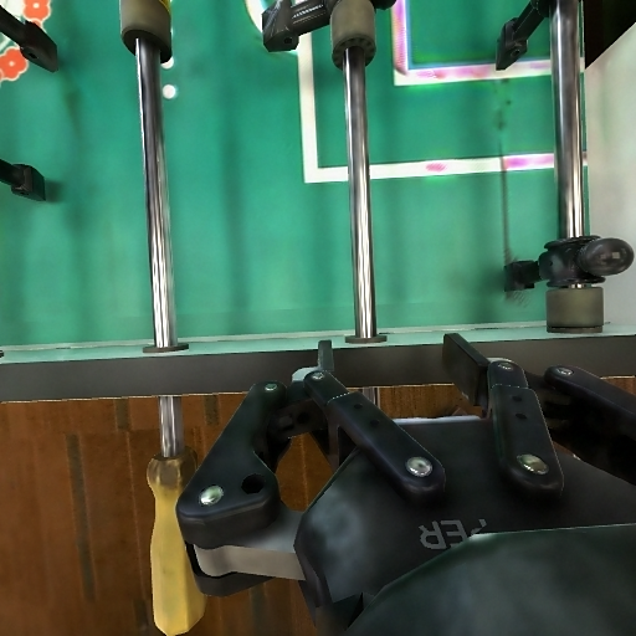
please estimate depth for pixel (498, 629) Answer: The camera is 31 millimetres from pixel (498, 629).
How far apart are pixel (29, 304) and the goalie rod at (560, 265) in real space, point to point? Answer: Estimated: 471 millimetres.
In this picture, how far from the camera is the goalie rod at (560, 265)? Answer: That's 207 millimetres.
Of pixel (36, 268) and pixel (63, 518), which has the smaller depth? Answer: Pretty sure it's pixel (36, 268).
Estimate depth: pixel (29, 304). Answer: The camera is 307 millimetres from pixel (29, 304).
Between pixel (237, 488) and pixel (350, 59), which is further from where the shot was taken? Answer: I think pixel (350, 59).
